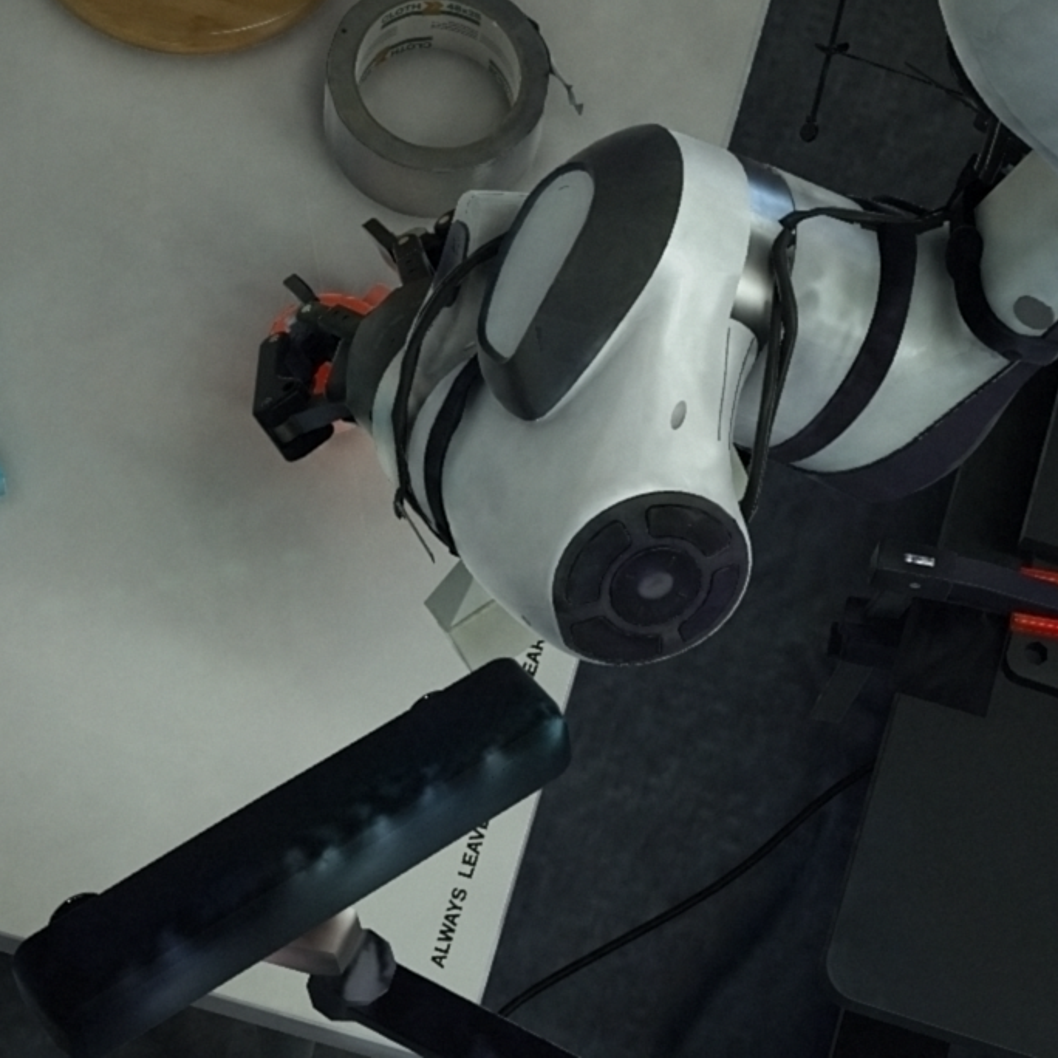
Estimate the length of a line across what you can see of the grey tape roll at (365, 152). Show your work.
True span ≈ 11.1 cm
Edge pixels: (331, 151), (541, 34)
Apparent span = √((541 − 331)² + (151 − 34)²) = 240 px
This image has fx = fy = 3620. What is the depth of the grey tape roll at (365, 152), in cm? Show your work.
Distance from the camera = focal length × true span ÷ apparent span = 3620 × 11.1 ÷ 240 = 167.4 cm
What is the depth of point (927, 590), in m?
1.612
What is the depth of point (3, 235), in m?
1.655
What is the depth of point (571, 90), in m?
1.668
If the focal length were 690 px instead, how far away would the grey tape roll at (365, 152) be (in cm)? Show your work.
Distance from the camera = focal length × true span ÷ apparent span = 690 × 11.1 ÷ 240 = 31.9 cm
